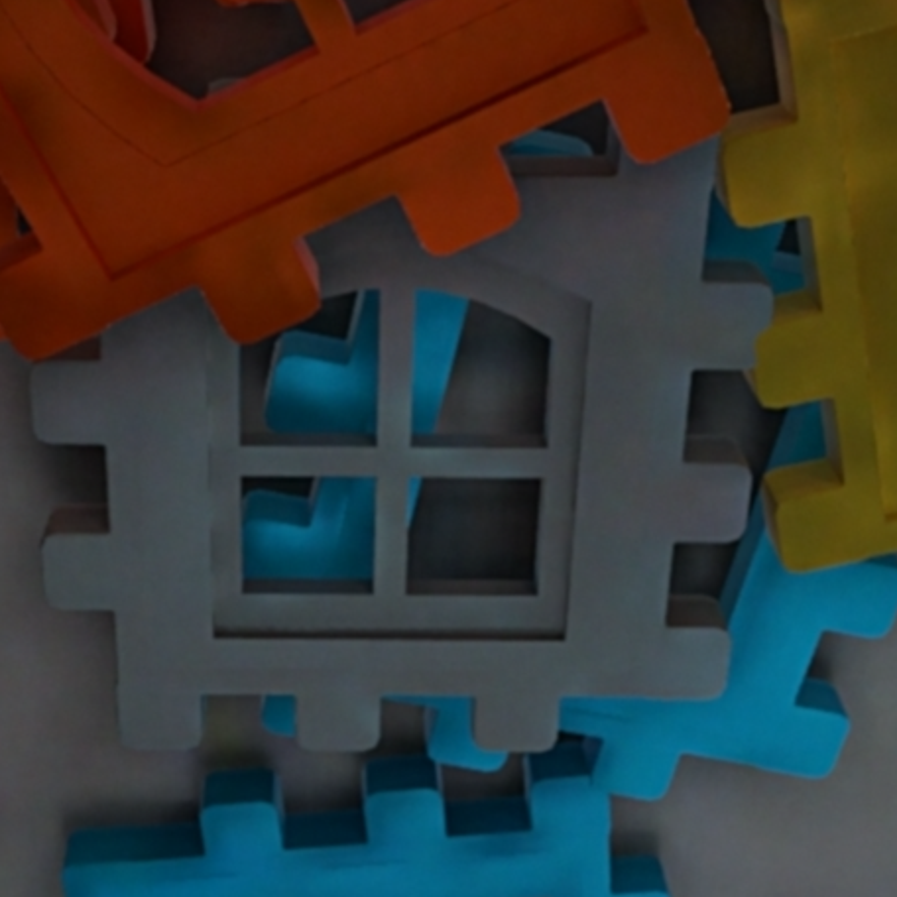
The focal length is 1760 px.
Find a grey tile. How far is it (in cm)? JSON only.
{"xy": [370, 640], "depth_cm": 13.9}
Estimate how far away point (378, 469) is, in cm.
13.3
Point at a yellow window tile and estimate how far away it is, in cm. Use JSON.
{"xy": [888, 307], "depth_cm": 12.8}
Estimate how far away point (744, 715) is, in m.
0.148
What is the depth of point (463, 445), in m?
0.133
